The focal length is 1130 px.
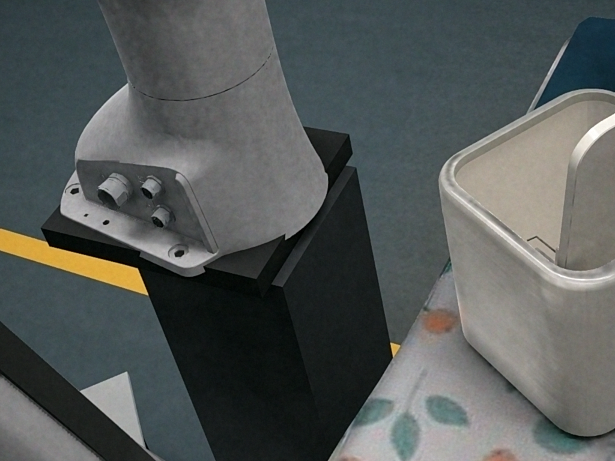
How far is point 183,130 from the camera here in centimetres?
80.5

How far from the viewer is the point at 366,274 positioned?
1.01m

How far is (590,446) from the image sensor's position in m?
0.71

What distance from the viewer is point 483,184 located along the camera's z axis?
2.418 ft

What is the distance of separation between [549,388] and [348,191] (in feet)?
0.97

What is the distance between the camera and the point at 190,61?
2.498 feet

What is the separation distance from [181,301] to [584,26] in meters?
0.44

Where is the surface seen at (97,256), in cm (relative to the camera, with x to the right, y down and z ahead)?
(-17.0, 2.1, 91.5)

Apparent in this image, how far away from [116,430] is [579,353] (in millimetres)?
409

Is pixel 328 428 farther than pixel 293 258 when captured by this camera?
Yes

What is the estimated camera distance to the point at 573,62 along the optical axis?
990mm

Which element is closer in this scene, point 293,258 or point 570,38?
point 293,258

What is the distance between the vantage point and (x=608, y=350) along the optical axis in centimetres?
65.2

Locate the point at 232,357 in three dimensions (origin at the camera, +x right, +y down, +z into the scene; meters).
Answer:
(-0.064, 0.108, 0.966)

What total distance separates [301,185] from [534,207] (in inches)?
7.31

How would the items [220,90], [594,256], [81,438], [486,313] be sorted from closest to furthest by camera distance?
[81,438] → [594,256] → [486,313] → [220,90]

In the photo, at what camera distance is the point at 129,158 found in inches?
33.40

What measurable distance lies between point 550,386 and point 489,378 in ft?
0.23

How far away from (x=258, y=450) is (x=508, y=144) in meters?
0.46

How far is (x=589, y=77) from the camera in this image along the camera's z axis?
97.1cm

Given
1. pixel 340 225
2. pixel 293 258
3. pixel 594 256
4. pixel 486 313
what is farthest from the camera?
pixel 340 225

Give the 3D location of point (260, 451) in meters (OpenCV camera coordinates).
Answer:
(-0.044, 0.208, 1.066)

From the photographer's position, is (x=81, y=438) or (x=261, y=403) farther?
(x=261, y=403)
